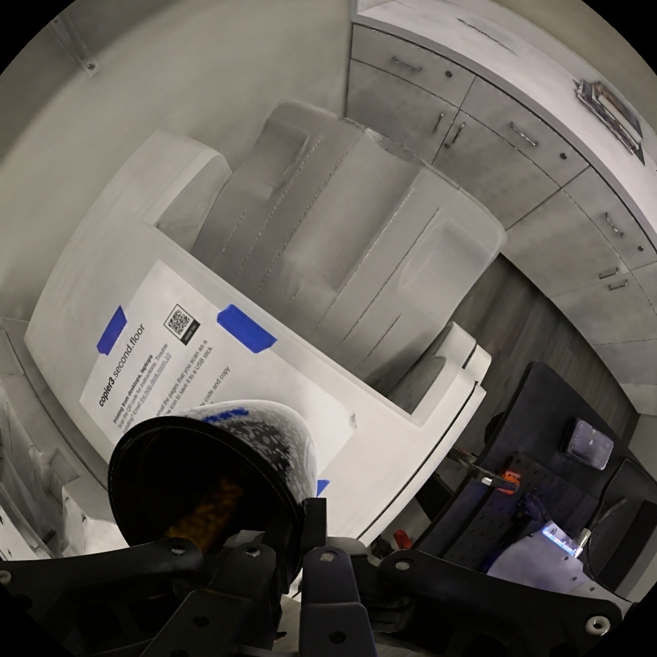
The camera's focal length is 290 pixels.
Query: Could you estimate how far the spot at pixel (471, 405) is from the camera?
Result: The camera sees the spot at pixel (471, 405) at a depth of 0.265m.
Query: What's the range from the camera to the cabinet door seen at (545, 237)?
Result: From the lens, the cabinet door seen at (545, 237) is about 0.912m away.
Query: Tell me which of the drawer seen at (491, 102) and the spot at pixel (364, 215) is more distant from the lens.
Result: Of the pair the drawer seen at (491, 102) and the spot at pixel (364, 215), the one farther out is the drawer seen at (491, 102).
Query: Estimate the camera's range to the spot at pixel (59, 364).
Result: The camera sees the spot at pixel (59, 364) at a depth of 0.263m.
